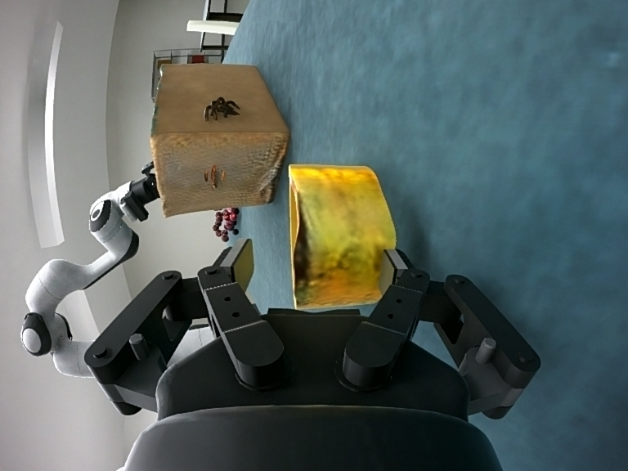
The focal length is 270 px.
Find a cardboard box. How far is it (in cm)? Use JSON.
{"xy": [239, 146], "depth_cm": 28.4}
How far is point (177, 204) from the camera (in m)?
0.321
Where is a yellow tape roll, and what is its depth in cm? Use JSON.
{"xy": [333, 247], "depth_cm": 13.2}
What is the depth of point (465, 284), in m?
0.100
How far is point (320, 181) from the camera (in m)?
0.139
